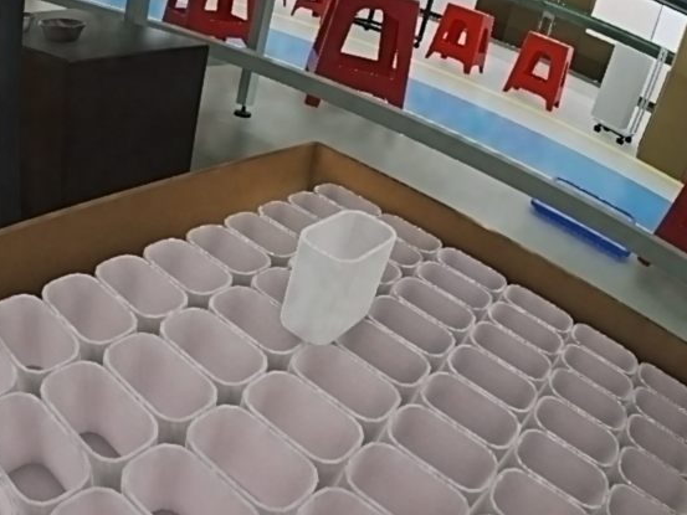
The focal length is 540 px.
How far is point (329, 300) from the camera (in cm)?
21.1
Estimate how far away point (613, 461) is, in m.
0.194
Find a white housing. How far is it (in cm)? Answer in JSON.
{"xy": [339, 274], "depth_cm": 20.4}
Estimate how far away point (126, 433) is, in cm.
19.1
